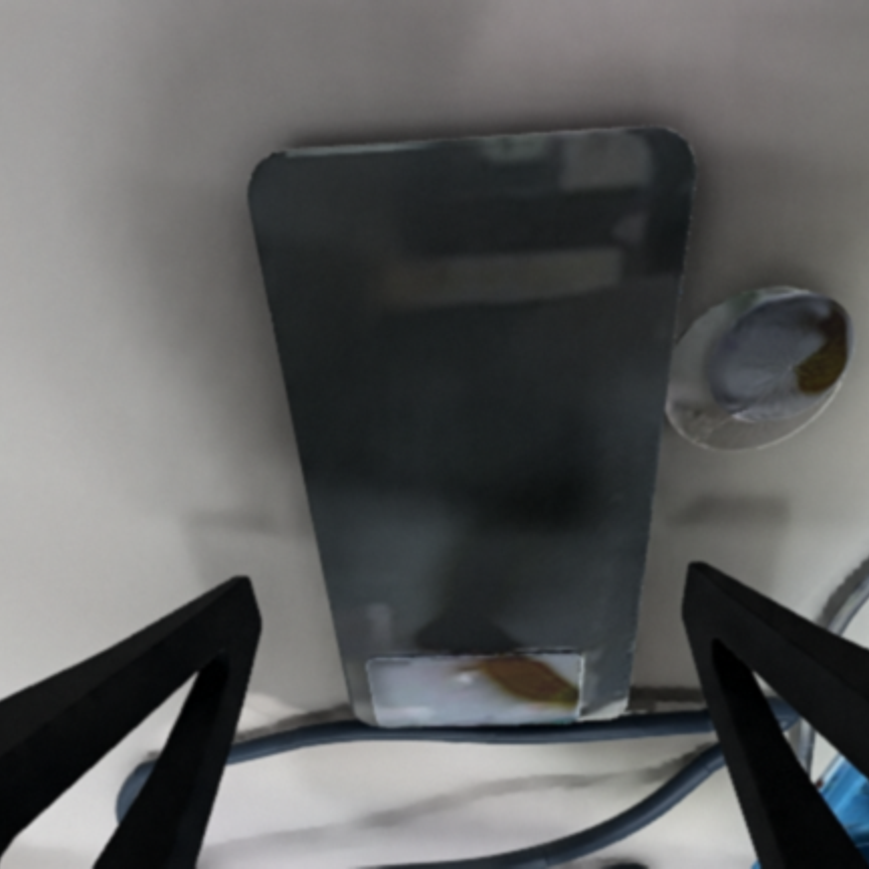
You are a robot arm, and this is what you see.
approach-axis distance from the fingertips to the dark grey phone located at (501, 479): 11 mm
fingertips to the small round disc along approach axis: 7 mm
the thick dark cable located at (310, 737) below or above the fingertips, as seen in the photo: below
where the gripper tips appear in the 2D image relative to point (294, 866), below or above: above
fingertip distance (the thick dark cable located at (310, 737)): 81 mm
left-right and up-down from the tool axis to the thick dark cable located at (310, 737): 45 mm to the left, 67 mm down
